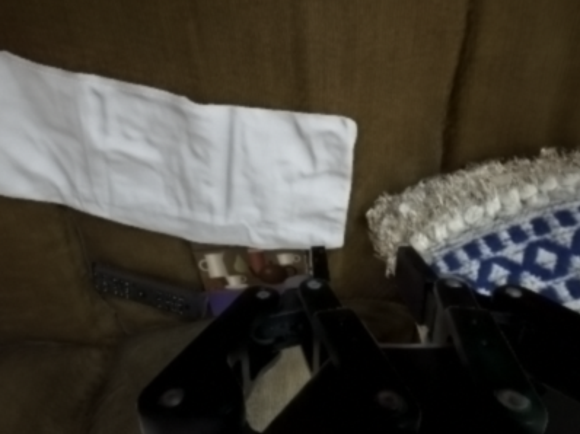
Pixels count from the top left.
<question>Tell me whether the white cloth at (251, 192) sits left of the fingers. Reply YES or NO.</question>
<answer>YES.</answer>
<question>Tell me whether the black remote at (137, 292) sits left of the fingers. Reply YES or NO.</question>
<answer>YES.</answer>
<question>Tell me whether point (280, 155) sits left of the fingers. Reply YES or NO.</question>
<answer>YES.</answer>
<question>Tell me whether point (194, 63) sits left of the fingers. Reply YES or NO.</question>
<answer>YES.</answer>
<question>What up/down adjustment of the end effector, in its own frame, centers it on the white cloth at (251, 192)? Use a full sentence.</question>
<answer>The TCP, moving up or down in the end effector's frame to center on the white cloth at (251, 192), needs to go 1.0 in down.</answer>
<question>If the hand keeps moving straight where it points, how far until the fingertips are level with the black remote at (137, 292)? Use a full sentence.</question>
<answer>Along the tool axis, the black remote at (137, 292) sits beyond the tool tip by 10.9 in.</answer>
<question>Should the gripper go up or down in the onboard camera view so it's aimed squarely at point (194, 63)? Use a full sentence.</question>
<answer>To line up on point (194, 63), the camera view shows the gripper should go up.</answer>
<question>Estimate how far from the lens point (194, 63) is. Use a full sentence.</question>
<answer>Looking through the camera, point (194, 63) is about 14.0 in away.</answer>
